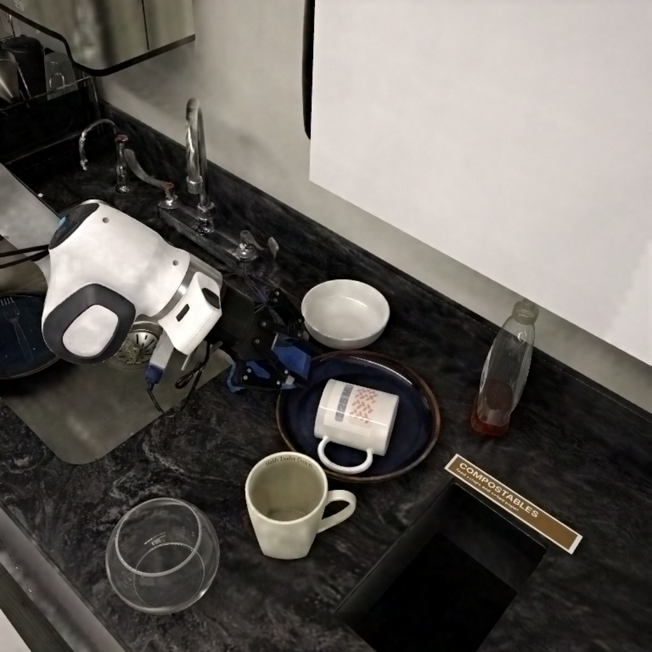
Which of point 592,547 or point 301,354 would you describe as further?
point 301,354

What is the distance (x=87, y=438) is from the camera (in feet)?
3.655

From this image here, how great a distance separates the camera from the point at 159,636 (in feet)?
2.490

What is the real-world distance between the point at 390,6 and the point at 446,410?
66.0 cm

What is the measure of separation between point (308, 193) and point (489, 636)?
697 millimetres

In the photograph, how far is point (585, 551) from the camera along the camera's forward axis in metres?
0.854

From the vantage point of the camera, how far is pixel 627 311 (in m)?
0.444

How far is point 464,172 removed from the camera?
476 millimetres

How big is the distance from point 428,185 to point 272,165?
2.241ft

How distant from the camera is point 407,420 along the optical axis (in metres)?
0.973

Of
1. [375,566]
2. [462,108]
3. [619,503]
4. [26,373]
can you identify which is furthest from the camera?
[26,373]

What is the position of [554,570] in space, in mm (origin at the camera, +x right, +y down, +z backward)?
(277, 297, -834)

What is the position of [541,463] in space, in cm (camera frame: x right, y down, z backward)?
(29.5, 18.8, -94.5)

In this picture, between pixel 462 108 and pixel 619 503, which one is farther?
pixel 619 503

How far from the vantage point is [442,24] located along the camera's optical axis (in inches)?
16.88

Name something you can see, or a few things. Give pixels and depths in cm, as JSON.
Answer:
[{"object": "beige mug", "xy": [289, 480], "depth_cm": 79.2}, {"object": "dish soap bottle", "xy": [502, 399], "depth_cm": 90.2}, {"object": "white mug", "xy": [341, 411], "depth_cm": 88.5}, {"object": "glass cup", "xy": [144, 559], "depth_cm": 81.6}, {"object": "white bowl", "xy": [349, 318], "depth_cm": 111.9}]

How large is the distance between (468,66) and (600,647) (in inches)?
26.02

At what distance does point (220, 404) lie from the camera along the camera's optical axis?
0.992 m
